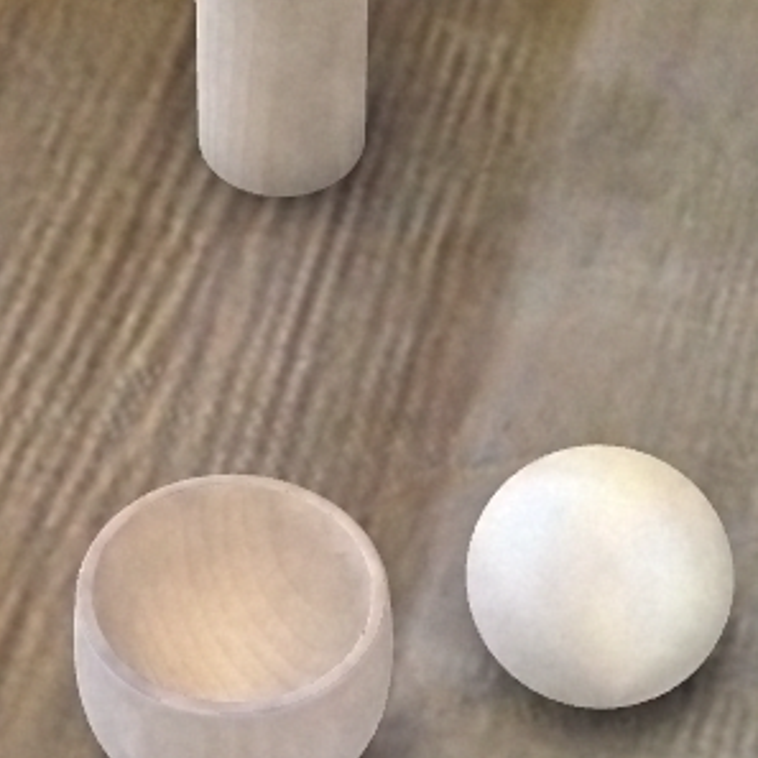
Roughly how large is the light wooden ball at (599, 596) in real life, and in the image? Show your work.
True size ≈ 4.2 cm
Edges: (599, 444), (599, 708)
Apparent size = 708 - 444 = 264 px
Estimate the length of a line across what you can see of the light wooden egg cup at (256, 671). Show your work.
True size ≈ 4.7 cm
Edges: (77, 671), (389, 671)
Apparent size = 389 - 77 = 312 px
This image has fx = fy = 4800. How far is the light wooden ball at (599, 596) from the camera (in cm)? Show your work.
Depth = focal length × true size / apparent size = 4800 × 4.2 / 264 = 76.4 cm
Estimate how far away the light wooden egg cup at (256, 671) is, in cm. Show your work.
Depth = focal length × true size / apparent size = 4800 × 4.7 / 312 = 72.3 cm
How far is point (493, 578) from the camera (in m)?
0.760
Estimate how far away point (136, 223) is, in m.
0.860
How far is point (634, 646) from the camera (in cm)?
75.2
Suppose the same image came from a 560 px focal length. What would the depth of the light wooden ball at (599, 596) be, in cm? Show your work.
Depth = focal length × true size / apparent size = 560 × 4.2 / 264 = 8.9 cm
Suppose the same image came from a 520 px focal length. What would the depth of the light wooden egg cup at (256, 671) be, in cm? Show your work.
Depth = focal length × true size / apparent size = 520 × 4.7 / 312 = 7.8 cm
